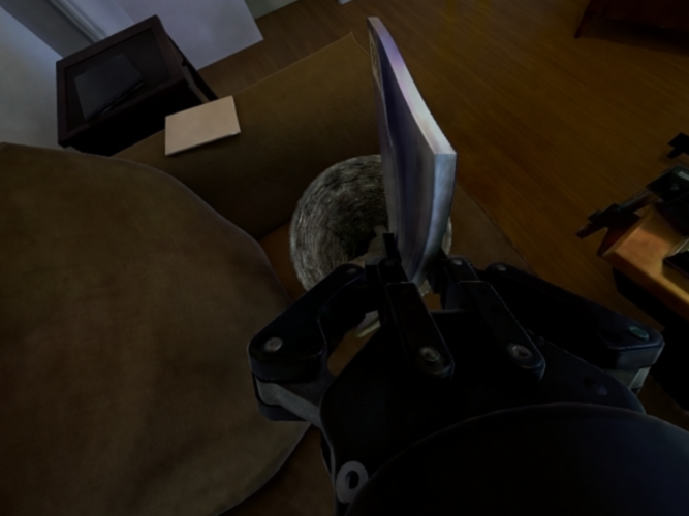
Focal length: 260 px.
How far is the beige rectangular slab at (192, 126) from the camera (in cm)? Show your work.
True span ≈ 17.6 cm
Edge pixels: (165, 136), (236, 113)
Apparent span = √((236 - 165)² + (136 - 113)²) = 75 px
Distance = focal length · true span / apparent span = 260 · 17.6 / 75 = 61.0 cm
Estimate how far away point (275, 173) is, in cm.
71.8
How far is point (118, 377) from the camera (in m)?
0.323
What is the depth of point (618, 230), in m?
0.461
